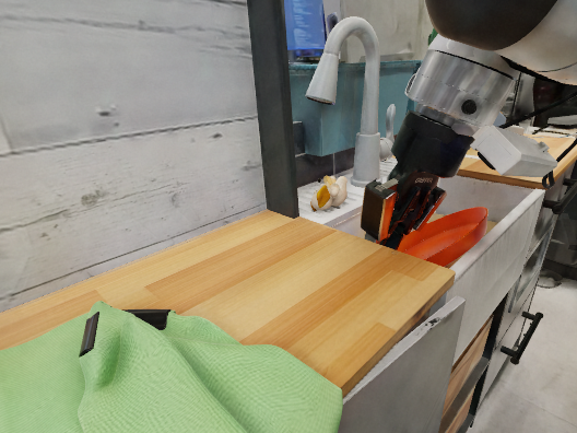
<question>In the actual world, the gray faucet seen at 320,83 is how far from pixel 108,126? Reply in plain English.</question>
<answer>About 0.239 m.</answer>
<question>In the actual world, the pale pink toy seen at 337,195 is how far from pixel 174,32? Reply in plain English.</question>
<answer>About 0.241 m.</answer>
<question>In the actual world, pixel 537,384 is how far from pixel 112,6? Reply in plain English.</question>
<answer>About 1.108 m.</answer>
